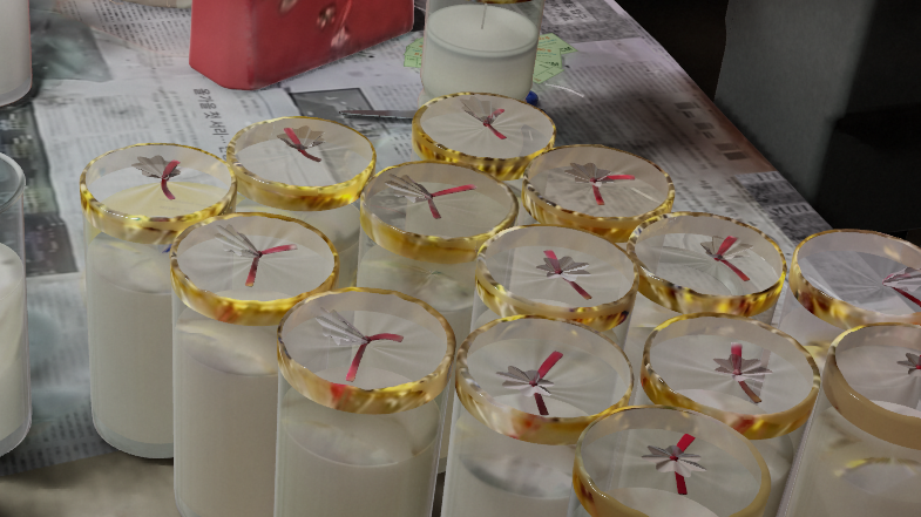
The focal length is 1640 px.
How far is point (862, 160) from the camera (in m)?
1.331
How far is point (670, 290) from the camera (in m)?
0.780
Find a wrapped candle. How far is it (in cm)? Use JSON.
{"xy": [334, 463], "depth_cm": 72.3}
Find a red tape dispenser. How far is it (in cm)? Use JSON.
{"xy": [235, 6], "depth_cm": 121.3}
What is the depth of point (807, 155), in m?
1.327
